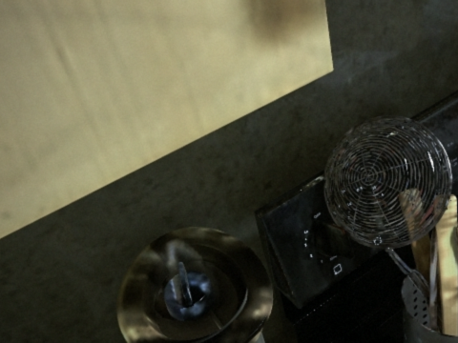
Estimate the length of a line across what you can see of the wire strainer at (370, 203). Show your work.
True size ≈ 14.3 cm
Edges: (324, 194), (441, 217)
Apparent size = √((441 − 324)² + (217 − 194)²) = 119 px
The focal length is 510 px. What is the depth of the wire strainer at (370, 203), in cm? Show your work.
Depth = focal length × true size ÷ apparent size = 510 × 14.3 ÷ 119 = 61.3 cm
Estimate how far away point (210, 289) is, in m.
0.530
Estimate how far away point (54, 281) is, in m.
0.584
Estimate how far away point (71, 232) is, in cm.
57.4
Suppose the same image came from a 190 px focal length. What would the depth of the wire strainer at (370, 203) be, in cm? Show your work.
Depth = focal length × true size ÷ apparent size = 190 × 14.3 ÷ 119 = 22.8 cm
